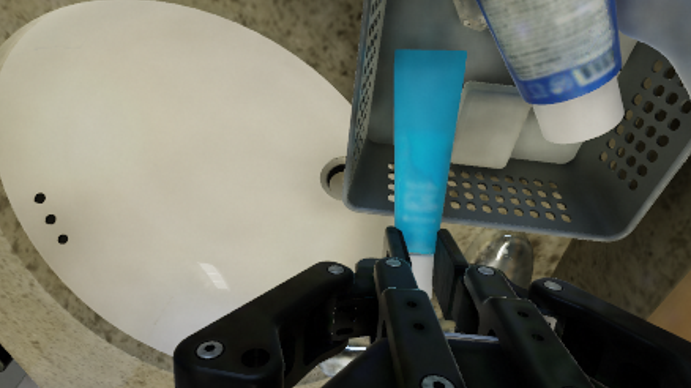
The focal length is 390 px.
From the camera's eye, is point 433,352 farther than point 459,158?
No

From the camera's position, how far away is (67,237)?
40.0cm

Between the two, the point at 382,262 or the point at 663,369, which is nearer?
the point at 663,369

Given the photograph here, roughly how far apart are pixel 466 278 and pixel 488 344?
0.109 ft

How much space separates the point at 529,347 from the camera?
0.276 ft

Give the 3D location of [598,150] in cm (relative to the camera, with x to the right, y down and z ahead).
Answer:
(14.2, -2.4, 22.5)

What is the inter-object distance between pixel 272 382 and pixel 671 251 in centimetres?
21.3

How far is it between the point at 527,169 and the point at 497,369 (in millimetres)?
181

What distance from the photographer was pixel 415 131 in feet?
0.54

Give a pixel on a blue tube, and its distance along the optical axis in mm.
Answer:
(426,122), 164 mm

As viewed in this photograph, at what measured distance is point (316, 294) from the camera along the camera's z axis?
0.11m

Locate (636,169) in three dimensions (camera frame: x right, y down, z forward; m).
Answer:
(0.145, -0.012, 0.200)

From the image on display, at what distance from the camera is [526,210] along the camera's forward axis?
0.712 ft

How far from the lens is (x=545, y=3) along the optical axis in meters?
0.17

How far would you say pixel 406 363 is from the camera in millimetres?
76

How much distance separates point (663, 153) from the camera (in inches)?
7.31

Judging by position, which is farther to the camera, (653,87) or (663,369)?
(653,87)

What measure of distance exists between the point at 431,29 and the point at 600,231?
0.453 ft
